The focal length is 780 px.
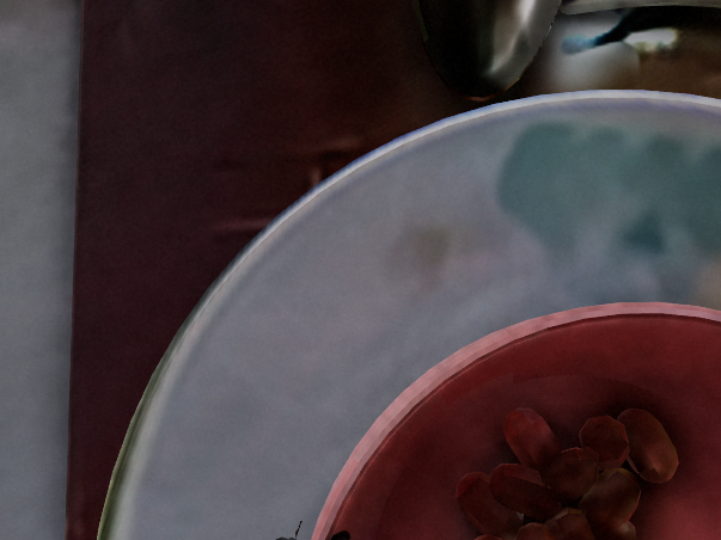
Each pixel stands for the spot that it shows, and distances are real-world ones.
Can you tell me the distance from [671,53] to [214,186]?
148mm

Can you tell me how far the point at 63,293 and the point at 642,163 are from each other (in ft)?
0.608

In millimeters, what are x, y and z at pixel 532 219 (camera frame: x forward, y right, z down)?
(164, 36, -11)

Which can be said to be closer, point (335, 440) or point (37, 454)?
point (335, 440)

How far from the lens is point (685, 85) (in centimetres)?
23.9

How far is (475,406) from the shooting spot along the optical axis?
0.155 metres

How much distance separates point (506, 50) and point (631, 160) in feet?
0.292

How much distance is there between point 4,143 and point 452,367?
210 millimetres

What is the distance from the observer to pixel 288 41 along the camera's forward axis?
250mm

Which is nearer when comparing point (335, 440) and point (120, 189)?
point (335, 440)

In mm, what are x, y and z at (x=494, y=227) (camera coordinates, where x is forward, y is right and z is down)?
(165, 28, -9)

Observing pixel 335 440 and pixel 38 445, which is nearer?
pixel 335 440

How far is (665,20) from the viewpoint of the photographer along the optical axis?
24.2 cm

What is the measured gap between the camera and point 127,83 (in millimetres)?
252

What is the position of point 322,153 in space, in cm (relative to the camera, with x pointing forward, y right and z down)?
(24.4, -1.2, -3.7)

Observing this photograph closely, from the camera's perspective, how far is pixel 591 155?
0.159 m

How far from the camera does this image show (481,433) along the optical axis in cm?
15.7

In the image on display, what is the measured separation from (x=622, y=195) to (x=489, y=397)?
51 mm

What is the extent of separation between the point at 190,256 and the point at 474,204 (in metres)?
0.111

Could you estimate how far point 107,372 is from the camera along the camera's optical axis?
0.240 meters

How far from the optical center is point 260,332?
0.520ft
